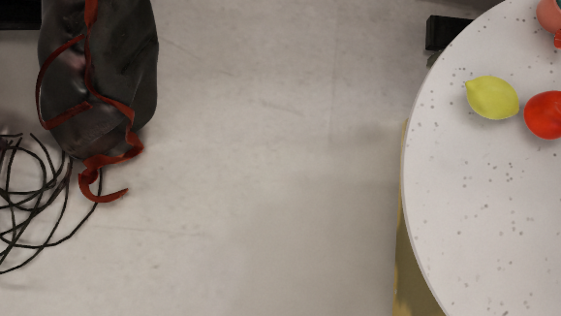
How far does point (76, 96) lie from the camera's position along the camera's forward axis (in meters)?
0.885

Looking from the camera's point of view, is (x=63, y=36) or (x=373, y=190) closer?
(x=63, y=36)

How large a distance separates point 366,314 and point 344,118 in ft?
1.269

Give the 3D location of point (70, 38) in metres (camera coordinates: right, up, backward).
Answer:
(-0.303, 0.172, -0.784)

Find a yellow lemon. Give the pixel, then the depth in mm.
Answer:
(489, 101), 509 mm

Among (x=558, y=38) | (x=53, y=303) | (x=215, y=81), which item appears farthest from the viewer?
(x=215, y=81)

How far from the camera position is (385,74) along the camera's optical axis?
1.140 m

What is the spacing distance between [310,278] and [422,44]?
54.0 cm

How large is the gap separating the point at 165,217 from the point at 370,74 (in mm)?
508

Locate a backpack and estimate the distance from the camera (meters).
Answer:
(86, 96), 0.875 meters

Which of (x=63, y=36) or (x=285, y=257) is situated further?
(x=285, y=257)

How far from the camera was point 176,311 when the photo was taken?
40.25 inches

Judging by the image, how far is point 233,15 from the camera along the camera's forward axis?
1.138 meters

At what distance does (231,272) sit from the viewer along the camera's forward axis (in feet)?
3.422

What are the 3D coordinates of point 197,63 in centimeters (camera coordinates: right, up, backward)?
(-17.0, 19.2, -111.3)

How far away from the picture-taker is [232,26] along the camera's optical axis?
3.718ft

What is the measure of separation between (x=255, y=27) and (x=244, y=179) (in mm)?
319

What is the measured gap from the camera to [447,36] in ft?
3.671

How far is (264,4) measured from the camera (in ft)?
3.766
